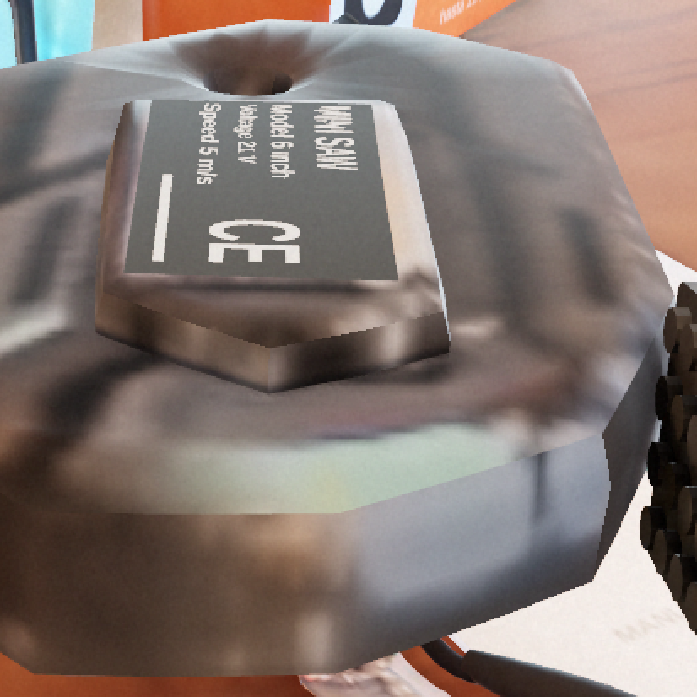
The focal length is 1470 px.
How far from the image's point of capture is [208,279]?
96mm

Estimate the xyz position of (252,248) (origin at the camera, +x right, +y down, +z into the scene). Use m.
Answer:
(-0.007, -0.007, 0.099)

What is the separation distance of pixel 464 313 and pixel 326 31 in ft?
0.181

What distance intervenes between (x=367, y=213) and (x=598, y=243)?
19mm

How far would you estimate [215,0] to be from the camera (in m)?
0.462

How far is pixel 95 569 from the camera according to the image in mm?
84

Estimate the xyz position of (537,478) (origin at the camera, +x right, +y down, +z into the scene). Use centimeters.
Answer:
(1.2, 0.8, 9.2)

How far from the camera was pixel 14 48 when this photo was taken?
1.136 feet

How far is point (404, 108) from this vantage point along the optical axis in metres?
0.132

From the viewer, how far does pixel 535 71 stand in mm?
141

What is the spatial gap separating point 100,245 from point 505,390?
31mm

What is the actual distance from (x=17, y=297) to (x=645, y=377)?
43 millimetres

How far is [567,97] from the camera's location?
137 millimetres

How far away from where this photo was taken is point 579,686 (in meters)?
0.228
